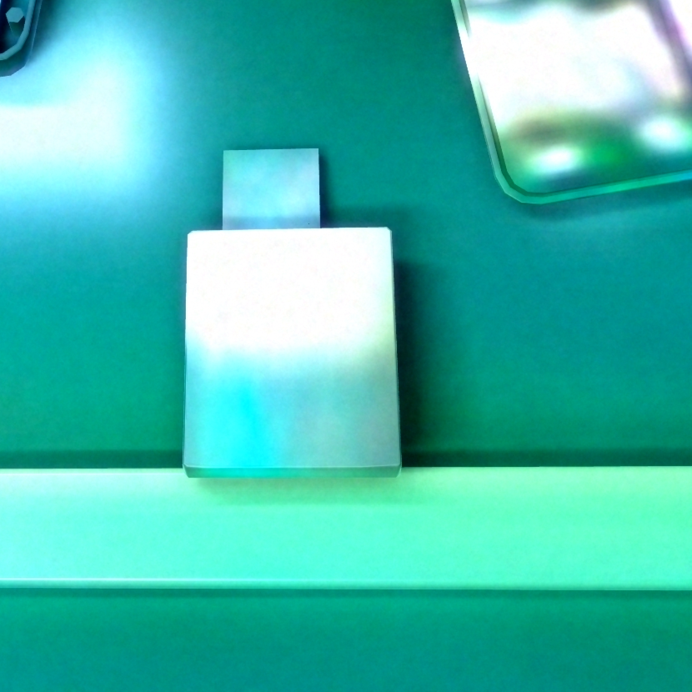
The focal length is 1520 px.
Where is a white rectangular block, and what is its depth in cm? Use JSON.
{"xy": [288, 308], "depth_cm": 50.5}
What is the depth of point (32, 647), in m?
0.488
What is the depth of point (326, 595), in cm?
48.5
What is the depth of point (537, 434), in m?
0.503
